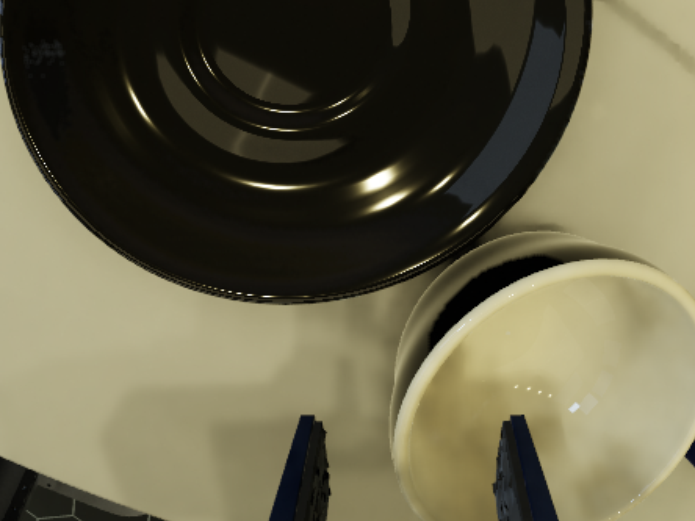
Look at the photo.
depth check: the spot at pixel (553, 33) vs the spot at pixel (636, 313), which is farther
the spot at pixel (636, 313)

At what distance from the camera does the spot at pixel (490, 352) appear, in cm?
21.6 cm

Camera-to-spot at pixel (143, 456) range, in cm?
23.1 cm

